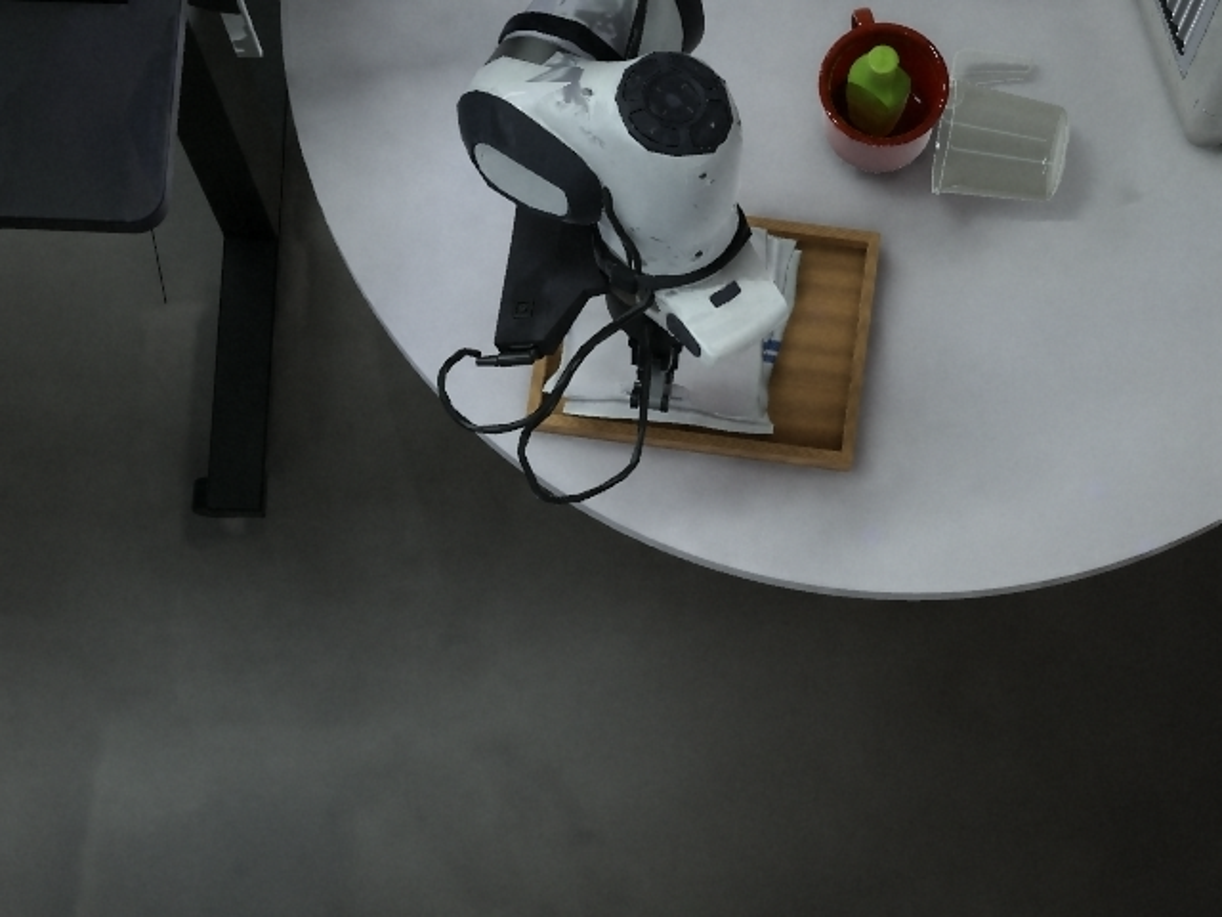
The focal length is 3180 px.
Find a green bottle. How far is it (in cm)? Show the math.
Position in the image: (869, 88)
Endpoints: (848, 74), (904, 103)
Span in pixels = √((904 − 848)² + (103 − 74)²) = 63 px
Physical span ≈ 4.4 cm
Distance = focal length × physical span ÷ span in pixels = 3180 × 4.4 ÷ 63 = 222.1 cm
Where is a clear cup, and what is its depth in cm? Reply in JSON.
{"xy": [1035, 136], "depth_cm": 221.7}
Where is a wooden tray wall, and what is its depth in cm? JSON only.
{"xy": [802, 455], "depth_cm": 221.5}
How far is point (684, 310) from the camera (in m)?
1.971
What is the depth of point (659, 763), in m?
2.941
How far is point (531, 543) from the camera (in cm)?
299.2
